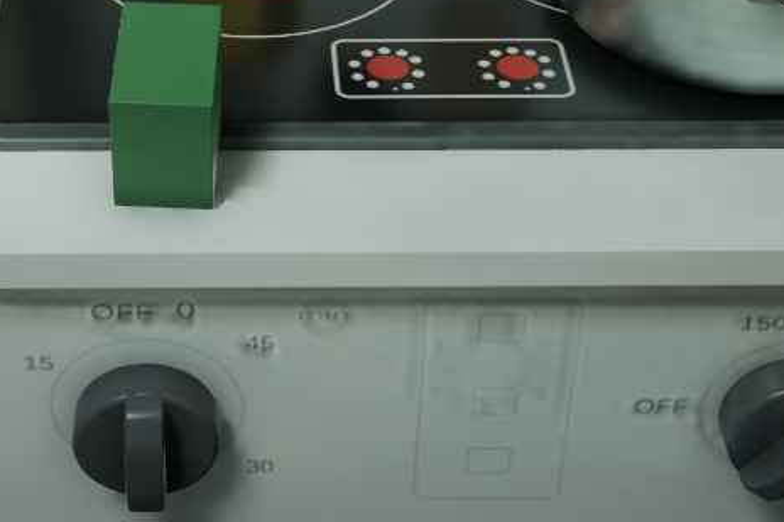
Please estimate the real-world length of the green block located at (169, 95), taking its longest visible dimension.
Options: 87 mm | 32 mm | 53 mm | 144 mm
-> 53 mm
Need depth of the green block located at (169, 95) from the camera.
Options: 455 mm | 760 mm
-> 455 mm
